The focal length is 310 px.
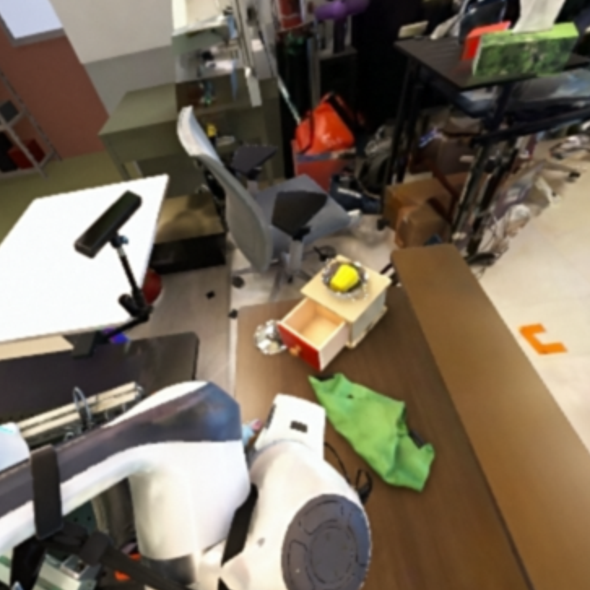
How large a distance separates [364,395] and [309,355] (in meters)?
0.14

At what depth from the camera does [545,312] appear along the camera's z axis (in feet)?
5.19

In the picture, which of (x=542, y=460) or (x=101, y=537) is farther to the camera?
(x=542, y=460)

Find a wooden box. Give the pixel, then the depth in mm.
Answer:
(330,317), 770 mm

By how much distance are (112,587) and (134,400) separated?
11.17 inches

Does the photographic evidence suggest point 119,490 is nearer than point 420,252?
Yes

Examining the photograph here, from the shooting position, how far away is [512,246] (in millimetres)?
1886

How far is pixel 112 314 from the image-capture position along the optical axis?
2.804 ft

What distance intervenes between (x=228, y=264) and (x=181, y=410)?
1.84m

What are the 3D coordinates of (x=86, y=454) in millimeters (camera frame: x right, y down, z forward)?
(-135, 104, 184)

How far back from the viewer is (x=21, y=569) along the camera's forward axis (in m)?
0.38

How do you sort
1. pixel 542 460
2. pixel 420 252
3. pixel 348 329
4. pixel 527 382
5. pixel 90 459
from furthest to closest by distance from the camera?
pixel 420 252 → pixel 348 329 → pixel 527 382 → pixel 542 460 → pixel 90 459

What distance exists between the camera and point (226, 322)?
169.7 cm

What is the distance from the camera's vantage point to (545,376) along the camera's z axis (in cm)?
138.0

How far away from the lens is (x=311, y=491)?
0.22 metres

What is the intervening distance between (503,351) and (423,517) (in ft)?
1.02

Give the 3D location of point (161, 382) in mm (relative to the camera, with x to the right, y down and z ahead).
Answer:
(-307, 203, 663)

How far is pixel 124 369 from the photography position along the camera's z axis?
0.69 meters

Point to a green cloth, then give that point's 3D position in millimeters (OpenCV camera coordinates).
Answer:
(407, 459), at (196, 308, 580)
